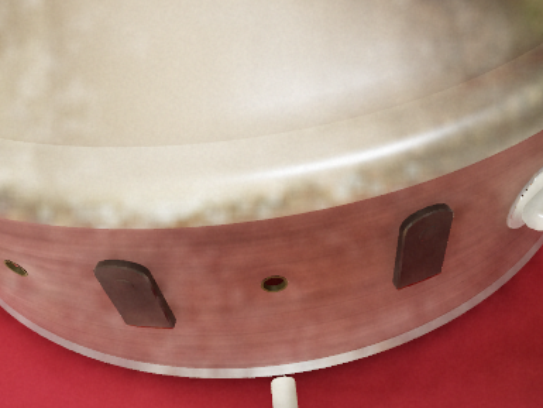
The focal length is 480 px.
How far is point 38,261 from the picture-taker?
0.461 ft

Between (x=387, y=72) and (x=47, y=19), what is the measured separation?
0.092m

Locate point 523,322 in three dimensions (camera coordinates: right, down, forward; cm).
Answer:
(9.7, 4.6, 17.7)

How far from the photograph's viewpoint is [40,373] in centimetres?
19.2

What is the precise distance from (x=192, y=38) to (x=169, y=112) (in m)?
0.021

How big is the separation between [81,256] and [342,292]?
7.4cm

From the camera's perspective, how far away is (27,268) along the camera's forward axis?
14.9cm

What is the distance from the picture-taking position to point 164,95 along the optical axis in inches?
4.91

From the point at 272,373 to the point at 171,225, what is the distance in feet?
0.277

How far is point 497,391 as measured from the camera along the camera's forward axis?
0.529ft

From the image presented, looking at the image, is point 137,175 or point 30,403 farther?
point 30,403

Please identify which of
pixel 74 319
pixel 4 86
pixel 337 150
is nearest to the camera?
pixel 337 150

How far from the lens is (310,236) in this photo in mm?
123

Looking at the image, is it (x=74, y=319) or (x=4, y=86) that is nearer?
(x=4, y=86)

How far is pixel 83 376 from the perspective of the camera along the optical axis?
0.189 meters

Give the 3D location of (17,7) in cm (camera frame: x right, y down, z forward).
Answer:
(-6.9, -5.3, 14.3)

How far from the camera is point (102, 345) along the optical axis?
0.587 feet

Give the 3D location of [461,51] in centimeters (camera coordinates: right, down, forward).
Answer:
(5.0, -3.9, 12.8)

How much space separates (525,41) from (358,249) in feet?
0.236

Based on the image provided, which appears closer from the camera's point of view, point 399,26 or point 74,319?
point 399,26

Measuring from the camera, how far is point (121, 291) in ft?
0.447

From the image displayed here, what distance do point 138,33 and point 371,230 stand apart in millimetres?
79

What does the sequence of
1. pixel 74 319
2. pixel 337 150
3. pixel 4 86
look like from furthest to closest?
pixel 74 319, pixel 4 86, pixel 337 150
